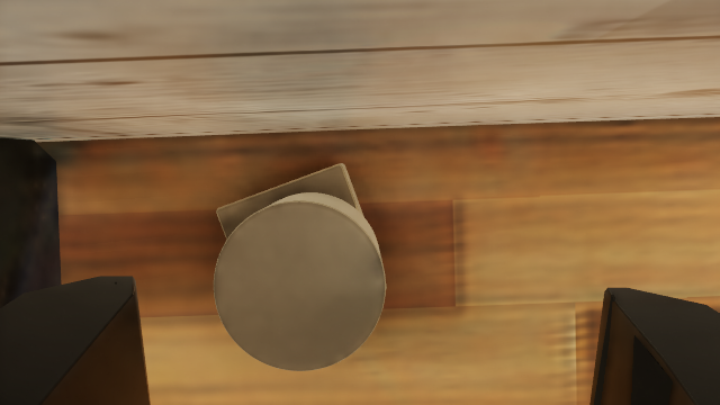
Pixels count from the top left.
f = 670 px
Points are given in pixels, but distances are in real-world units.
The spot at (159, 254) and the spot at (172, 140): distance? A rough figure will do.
Roughly 3 centimeters.

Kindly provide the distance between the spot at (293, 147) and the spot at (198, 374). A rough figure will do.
Looks like 6 centimeters.

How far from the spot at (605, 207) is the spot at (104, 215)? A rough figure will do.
About 13 centimeters, straight-line.

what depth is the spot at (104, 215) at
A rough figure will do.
The depth is 17 centimeters.

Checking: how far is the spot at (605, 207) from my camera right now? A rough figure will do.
It's roughly 17 centimeters from the lens.

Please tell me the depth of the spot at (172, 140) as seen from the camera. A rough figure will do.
About 17 centimeters.

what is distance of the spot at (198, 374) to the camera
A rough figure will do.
Estimated at 17 centimeters.

